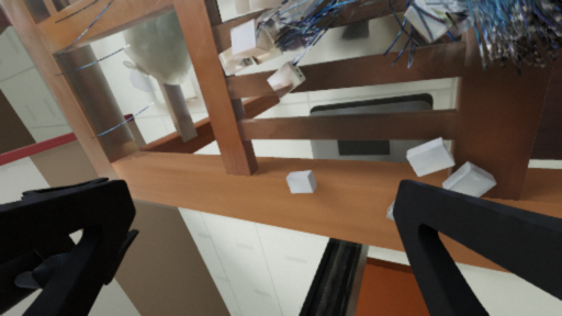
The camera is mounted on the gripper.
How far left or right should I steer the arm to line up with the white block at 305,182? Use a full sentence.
The arm's lateral step to align the jaws with the white block at 305,182 is 0.037 m to the right.
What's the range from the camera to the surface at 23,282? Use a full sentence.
In this image, the depth of the surface at 23,282 is roughly 0.230 m.
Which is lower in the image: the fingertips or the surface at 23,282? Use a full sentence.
In the image, the surface at 23,282 appears lower than the fingertips.
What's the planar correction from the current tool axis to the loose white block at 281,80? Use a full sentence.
The gripper is lined up with the loose white block at 281,80 once it moves 0.006 m to the right and 0.006 m up.
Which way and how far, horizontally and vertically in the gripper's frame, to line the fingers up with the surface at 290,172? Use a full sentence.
In the gripper's frame, pointing the fingers straight at the surface at 290,172 calls for a shift of 0.019 m to the right and 0.117 m down.
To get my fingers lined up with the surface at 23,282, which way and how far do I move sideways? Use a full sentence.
To be in line with the surface at 23,282, the fingertips should slide 0.242 m to the left.
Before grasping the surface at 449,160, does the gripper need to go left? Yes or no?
no
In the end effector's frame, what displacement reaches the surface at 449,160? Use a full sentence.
The fingertips will meet the surface at 449,160 after a gripper-frame move of 0.160 m to the right, 0.053 m down and 0.128 m forward.
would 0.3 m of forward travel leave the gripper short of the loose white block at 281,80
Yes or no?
no
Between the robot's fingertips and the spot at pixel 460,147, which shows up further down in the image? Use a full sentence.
The robot's fingertips are further down in the image.
